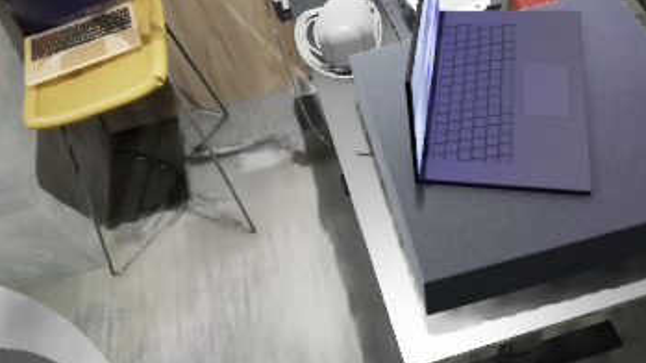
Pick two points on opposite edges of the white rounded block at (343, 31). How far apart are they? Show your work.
Real size ≈ 10.7 cm
Edge pixels: (316, 31), (373, 31)
Size in the image = 373 - 316 = 57 px
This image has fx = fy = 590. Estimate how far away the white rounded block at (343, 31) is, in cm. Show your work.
Distance = focal length × real size / size in the image = 590 × 10.7 / 57 = 110.8 cm
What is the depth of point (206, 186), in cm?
216.9
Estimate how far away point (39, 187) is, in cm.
172.3
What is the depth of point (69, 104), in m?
1.488
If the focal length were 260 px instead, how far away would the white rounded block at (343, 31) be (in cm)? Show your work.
Distance = focal length × real size / size in the image = 260 × 10.7 / 57 = 48.8 cm
